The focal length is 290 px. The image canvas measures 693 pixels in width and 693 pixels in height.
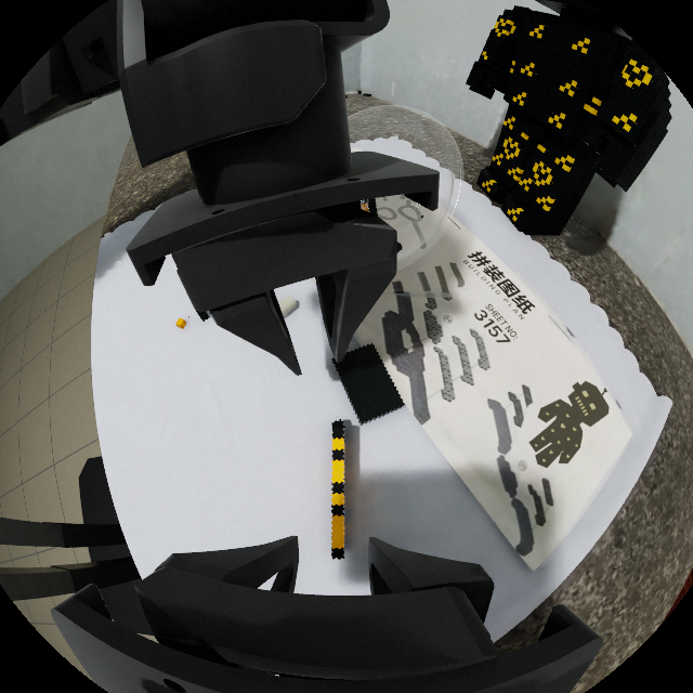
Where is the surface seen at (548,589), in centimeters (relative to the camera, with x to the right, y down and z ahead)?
(14.1, 17.0, 11.5)

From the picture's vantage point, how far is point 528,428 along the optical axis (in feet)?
0.590

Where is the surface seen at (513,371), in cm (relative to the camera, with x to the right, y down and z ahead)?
(13.2, 2.0, 20.2)

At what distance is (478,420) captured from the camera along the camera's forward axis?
184 mm

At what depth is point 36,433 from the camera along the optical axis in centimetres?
88.0

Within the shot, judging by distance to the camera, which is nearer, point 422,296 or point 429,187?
point 429,187

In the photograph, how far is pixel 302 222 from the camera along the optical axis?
78 millimetres

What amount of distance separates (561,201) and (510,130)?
0.113 metres

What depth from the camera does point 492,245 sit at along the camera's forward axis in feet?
0.896

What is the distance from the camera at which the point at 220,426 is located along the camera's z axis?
0.184 meters

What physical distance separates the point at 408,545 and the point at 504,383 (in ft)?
0.441

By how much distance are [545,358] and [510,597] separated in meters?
0.191

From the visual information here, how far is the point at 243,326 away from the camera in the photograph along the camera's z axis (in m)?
0.095

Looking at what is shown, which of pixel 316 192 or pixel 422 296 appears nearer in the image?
pixel 316 192

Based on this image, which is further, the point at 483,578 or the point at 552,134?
the point at 552,134

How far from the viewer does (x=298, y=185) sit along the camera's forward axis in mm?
72

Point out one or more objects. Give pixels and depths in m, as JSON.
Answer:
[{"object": "printed pattern sheet", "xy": [465, 324], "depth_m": 0.222}, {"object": "black block plate", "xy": [358, 369], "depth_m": 0.199}]

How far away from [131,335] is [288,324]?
15.6 cm
